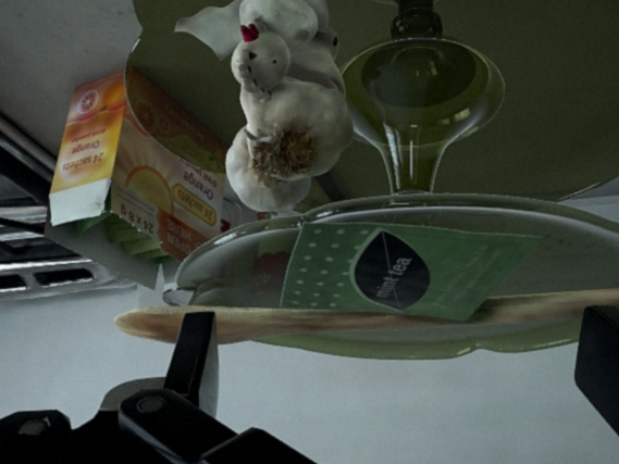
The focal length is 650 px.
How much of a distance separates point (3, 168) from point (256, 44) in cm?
42.1

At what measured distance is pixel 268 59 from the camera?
0.884 feet

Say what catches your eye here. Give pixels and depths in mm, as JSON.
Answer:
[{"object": "stove grate", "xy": [7, 164], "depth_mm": 599}, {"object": "white garlic bulb", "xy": [277, 136], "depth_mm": 280}, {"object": "mint tea sachet", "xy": [466, 273], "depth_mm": 250}]

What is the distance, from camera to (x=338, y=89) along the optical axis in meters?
0.306

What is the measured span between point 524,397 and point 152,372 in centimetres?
42.2

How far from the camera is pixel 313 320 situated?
1.002 ft

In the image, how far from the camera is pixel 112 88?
520 mm

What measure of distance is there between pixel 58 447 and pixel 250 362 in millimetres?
660

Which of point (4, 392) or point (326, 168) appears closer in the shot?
point (326, 168)

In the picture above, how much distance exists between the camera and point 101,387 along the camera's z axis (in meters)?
0.796

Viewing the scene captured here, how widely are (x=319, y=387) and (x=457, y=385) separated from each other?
0.146m

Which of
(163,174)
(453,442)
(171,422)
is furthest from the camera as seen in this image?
(453,442)

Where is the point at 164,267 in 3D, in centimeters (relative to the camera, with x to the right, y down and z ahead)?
(-13.5, 3.3, 60.3)

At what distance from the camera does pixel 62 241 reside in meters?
0.510

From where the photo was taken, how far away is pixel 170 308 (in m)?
0.312

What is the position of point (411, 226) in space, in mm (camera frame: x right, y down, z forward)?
(35, -2, 227)

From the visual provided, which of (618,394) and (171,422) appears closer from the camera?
(171,422)

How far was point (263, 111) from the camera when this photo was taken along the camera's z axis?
0.933 feet
